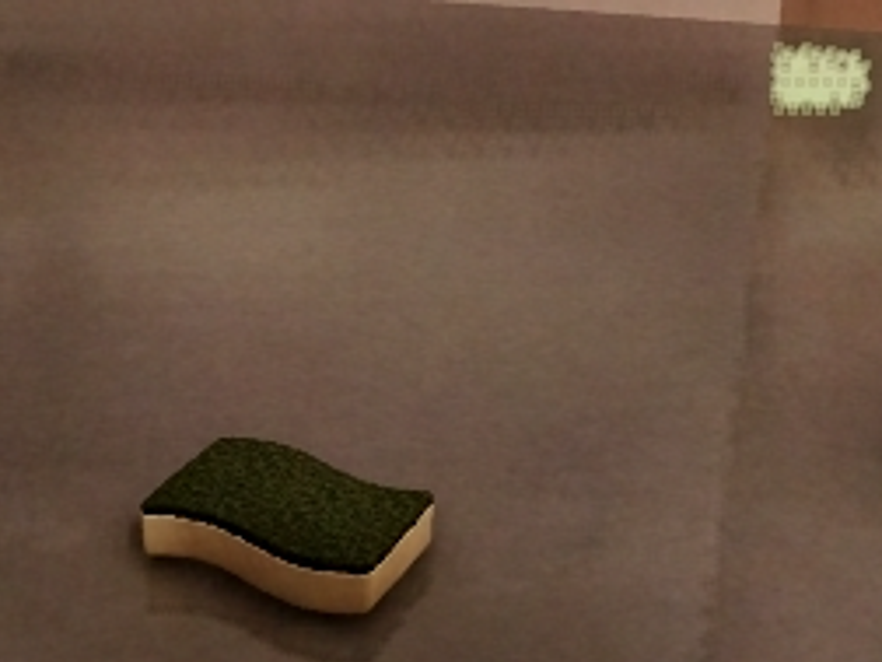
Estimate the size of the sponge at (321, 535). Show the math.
True size ≈ 11.4 cm
Opposite edges: (161, 483), (409, 564)
Apparent size = √((409 − 161)² + (564 − 483)²) = 261 px
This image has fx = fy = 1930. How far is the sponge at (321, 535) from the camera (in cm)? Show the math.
Distance from the camera = focal length × true size / apparent size = 1930 × 11.4 / 261 = 84.3 cm
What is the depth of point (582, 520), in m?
0.91
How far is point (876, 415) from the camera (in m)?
1.02
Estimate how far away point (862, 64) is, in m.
1.48
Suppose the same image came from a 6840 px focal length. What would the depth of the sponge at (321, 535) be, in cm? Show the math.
Distance from the camera = focal length × true size / apparent size = 6840 × 11.4 / 261 = 298.8 cm
